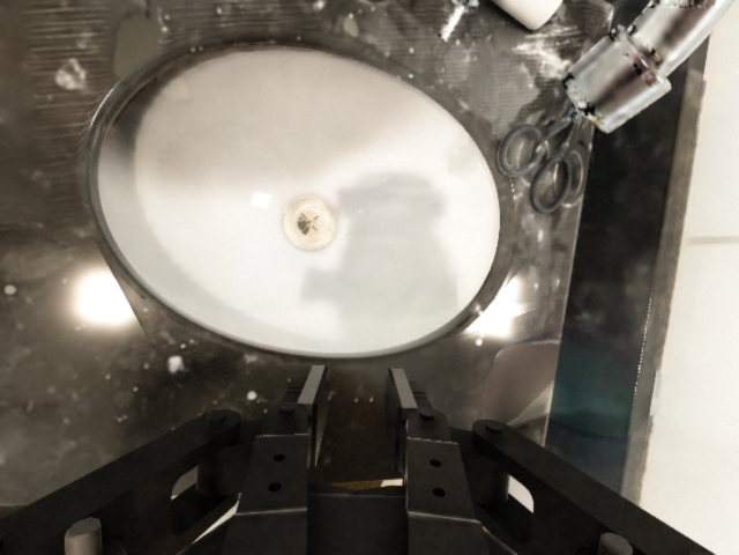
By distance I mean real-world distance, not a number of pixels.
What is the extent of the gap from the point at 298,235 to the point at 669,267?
0.329 meters

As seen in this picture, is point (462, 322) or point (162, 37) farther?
point (462, 322)

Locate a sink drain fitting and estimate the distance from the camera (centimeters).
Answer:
(318, 236), 39.1 centimeters

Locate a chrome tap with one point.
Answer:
(602, 97)

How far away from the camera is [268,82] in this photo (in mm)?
301

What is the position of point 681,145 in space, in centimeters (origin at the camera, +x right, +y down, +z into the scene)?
(24.5, -10.4, 28.4)

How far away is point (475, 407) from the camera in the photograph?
1.059 feet

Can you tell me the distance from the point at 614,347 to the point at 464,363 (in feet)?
0.406

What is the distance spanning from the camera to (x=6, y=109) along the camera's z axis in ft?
0.665

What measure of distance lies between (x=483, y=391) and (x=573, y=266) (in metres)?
0.150

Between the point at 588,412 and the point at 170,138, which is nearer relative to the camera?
the point at 170,138

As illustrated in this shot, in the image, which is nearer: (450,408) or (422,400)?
(422,400)

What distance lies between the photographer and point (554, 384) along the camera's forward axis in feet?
1.155

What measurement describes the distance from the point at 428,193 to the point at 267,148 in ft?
0.551

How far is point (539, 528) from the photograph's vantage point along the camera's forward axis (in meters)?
0.083

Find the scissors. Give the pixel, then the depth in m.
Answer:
(568, 124), 0.332 m

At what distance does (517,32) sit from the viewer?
0.314 m

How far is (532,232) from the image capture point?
33.3cm

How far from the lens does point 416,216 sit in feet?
1.285

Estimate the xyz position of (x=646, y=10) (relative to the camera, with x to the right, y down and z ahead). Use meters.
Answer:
(0.069, -0.066, 0.090)
